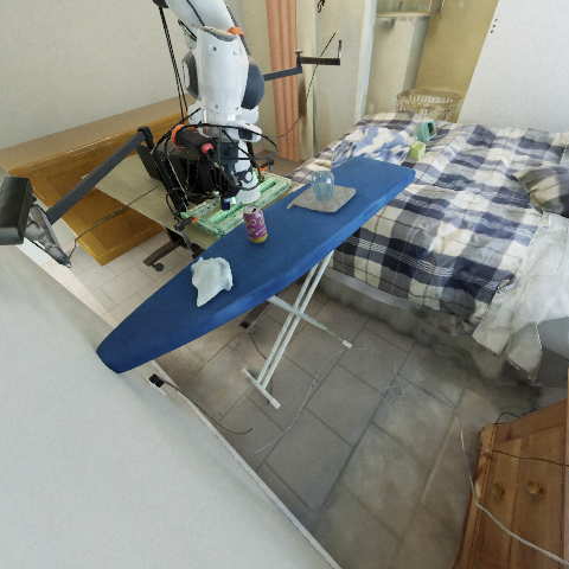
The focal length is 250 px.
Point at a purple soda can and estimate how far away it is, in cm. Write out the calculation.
Pixel: (254, 221)
Opposite edges: (250, 205), (258, 242)
Apparent size = √((258 − 250)² + (242 − 205)²) = 38 px
Actual size ≈ 12.3 cm
Distance = focal length × actual size ÷ apparent size = 250 × 12.3 ÷ 38 = 80.9 cm
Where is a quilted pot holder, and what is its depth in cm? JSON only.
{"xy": [331, 205], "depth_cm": 97.8}
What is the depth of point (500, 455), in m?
1.00
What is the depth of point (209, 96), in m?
0.52
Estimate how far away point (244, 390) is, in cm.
144.2
